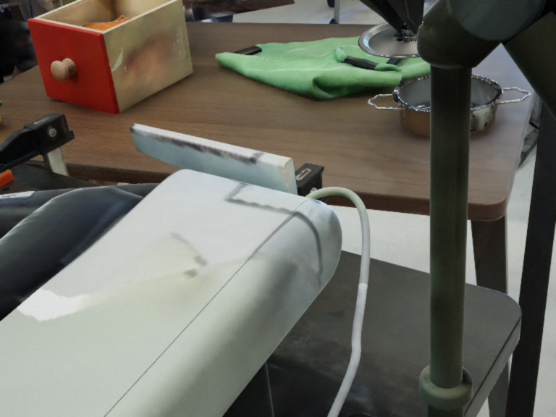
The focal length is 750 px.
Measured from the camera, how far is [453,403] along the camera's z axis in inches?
11.43

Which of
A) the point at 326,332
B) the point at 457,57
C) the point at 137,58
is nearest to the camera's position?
the point at 457,57

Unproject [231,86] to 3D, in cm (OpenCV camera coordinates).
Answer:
(-5.3, -13.8, 84.6)

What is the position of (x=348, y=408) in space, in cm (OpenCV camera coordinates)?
(3.6, 10.1, 37.6)

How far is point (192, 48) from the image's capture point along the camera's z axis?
985mm

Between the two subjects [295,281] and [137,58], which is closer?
[295,281]

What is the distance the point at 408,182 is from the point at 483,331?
0.214 m

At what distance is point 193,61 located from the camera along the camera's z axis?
940mm

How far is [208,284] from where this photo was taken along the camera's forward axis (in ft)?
0.830

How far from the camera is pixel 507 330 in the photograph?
415mm

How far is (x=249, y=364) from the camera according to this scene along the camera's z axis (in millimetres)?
256

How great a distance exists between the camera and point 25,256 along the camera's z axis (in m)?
0.303

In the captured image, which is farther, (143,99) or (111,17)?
(111,17)

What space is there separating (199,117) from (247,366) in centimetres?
54.5

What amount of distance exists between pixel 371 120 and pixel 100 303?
0.508m

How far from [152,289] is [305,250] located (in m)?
0.057

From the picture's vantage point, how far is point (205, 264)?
0.859 feet

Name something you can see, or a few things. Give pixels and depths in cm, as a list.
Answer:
- silver pot [411,114]: 67.3 cm
- white cable [355,332]: 31.2 cm
